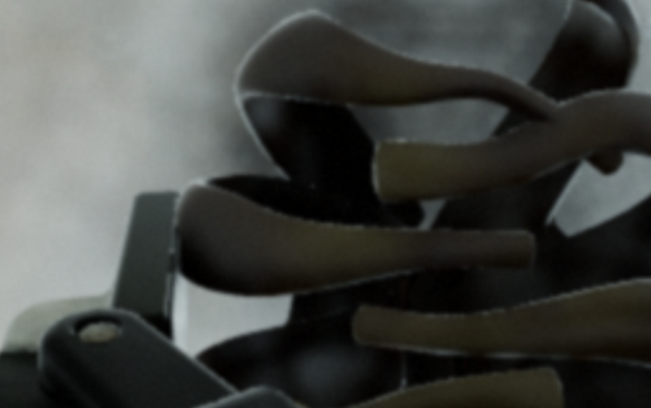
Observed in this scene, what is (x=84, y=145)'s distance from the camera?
6.71 inches

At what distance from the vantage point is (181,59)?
165mm

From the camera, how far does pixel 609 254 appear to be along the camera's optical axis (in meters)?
0.17

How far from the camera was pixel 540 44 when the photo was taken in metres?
0.17

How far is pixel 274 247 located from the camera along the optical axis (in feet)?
0.45

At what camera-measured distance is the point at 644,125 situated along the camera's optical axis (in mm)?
142

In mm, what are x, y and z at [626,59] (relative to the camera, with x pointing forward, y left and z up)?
(156, -40, 19)

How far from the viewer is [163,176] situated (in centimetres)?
17.6

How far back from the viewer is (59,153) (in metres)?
0.17

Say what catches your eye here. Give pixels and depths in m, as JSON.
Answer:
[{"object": "black hair clip", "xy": [505, 335], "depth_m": 0.135}]
